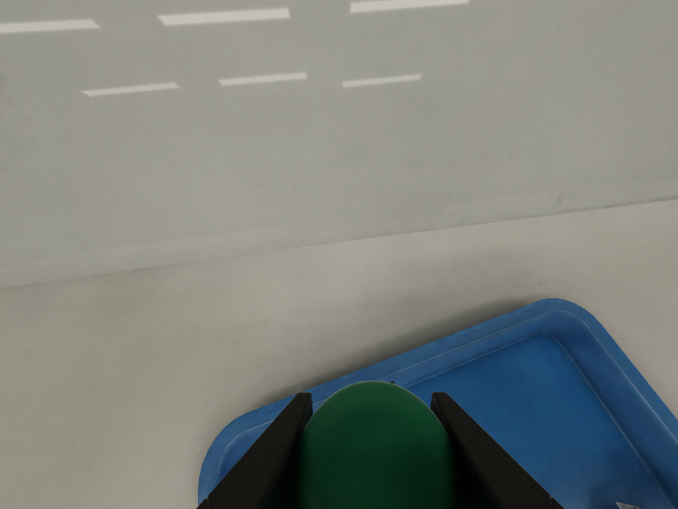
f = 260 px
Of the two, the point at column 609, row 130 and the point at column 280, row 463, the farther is the point at column 609, row 130.
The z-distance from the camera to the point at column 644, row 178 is 29.4 cm.
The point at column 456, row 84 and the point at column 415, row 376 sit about 26.6 cm from each other.
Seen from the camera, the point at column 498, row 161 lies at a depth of 27.3 cm.
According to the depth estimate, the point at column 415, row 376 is 22.5 cm from the camera.
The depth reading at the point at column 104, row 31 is 20.4 cm.
